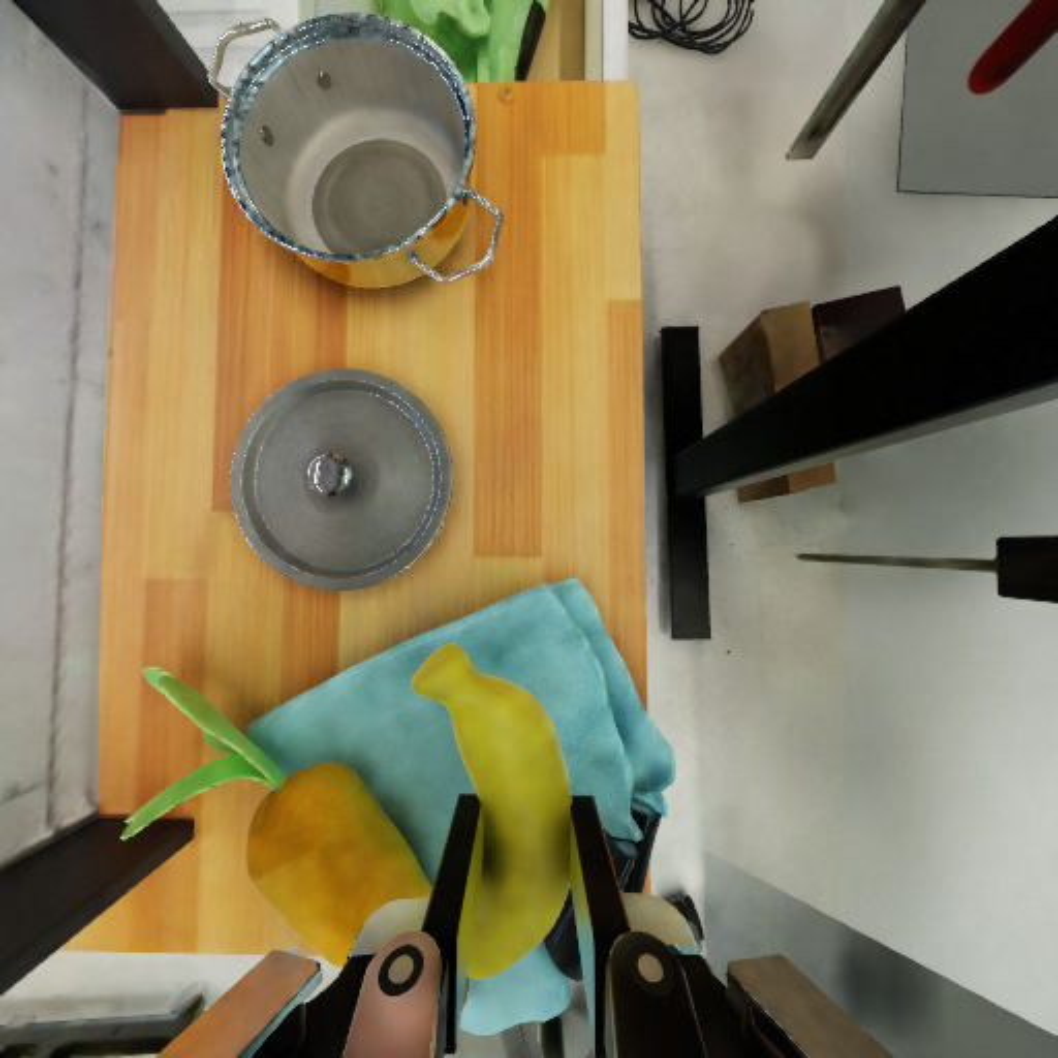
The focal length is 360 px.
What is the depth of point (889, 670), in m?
0.71
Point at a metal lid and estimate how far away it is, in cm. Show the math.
Position in the image: (346, 515)
Endpoints: (340, 367), (340, 590)
Apparent span = 590 − 367 = 223 px
Real span ≈ 9.9 cm
Distance = focal length × real span / apparent span = 360 × 9.9 / 223 = 16.0 cm
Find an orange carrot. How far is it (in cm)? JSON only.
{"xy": [294, 858], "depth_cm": 11.2}
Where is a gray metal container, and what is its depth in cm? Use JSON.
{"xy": [377, 182], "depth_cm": 16.8}
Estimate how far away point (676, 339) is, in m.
0.70
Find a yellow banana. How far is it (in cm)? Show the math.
Position in the image: (507, 769)
Endpoints: (477, 669), (532, 950)
Apparent span = √((532 − 477)² + (950 − 669)²) = 286 px
Real span ≈ 7.4 cm
Distance = focal length × real span / apparent span = 360 × 7.4 / 286 = 9.3 cm
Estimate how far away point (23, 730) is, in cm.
14.0
